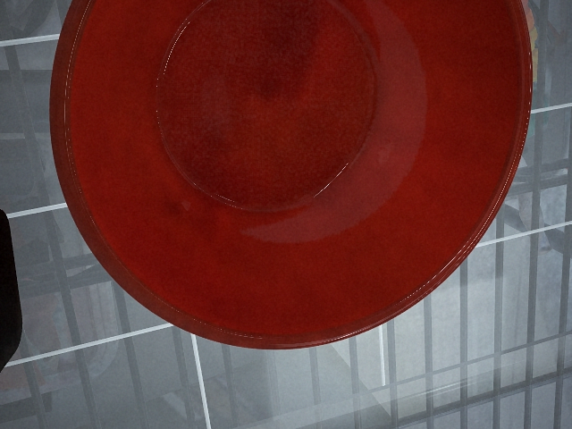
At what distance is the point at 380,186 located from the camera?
0.888 ft

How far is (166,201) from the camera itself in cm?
24.5

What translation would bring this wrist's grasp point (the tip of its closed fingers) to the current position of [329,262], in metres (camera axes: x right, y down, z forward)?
(0.014, 0.015, 0.151)

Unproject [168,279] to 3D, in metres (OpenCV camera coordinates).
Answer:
(-0.039, 0.022, 0.223)

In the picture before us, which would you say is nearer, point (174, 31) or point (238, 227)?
point (174, 31)

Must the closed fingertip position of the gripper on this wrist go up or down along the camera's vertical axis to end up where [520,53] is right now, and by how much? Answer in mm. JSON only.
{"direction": "up", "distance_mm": 59}

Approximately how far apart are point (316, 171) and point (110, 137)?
0.09 metres

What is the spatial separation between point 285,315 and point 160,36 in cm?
10.8

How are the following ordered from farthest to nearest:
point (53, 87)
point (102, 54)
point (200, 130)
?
point (200, 130), point (102, 54), point (53, 87)

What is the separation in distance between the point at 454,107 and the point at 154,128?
11.3 cm

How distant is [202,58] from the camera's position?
0.24m

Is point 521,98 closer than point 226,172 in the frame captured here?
Yes

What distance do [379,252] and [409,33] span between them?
0.08m

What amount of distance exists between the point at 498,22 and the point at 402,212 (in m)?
0.08

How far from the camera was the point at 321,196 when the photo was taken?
0.28m

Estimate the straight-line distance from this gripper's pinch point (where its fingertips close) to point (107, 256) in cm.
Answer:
10.8

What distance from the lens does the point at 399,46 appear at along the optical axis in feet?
0.85

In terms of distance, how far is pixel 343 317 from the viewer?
242 mm

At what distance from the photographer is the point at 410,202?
0.865 ft

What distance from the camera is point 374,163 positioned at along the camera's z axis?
0.27 m

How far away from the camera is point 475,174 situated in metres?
0.25

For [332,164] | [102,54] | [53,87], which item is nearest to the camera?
[53,87]

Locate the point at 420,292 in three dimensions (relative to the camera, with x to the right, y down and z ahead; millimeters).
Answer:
(49, 29, 244)

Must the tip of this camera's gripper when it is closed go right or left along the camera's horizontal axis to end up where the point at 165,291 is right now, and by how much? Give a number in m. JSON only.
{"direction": "left", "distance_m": 0.042}

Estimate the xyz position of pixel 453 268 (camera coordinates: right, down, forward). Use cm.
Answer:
(6.1, 2.0, 24.5)

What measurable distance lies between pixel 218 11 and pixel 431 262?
4.74 inches

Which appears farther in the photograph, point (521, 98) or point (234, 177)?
point (234, 177)
